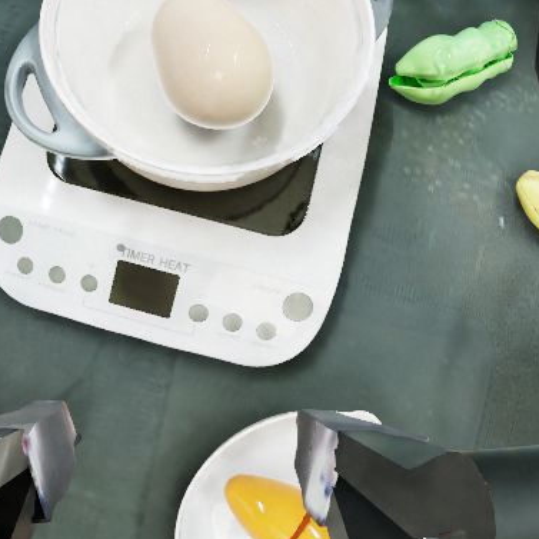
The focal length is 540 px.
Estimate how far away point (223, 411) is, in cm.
24.7
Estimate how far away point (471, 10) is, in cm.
27.2
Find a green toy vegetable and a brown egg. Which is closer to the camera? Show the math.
Green toy vegetable: pixel (441, 96), depth ~ 24.6 cm
Brown egg: pixel (216, 86), depth ~ 18.2 cm
Compare the depths: 18.2 < 24.6
Closer to the camera: brown egg
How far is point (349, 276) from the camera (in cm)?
25.5
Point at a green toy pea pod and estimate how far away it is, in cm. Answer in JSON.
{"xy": [491, 46], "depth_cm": 24.0}
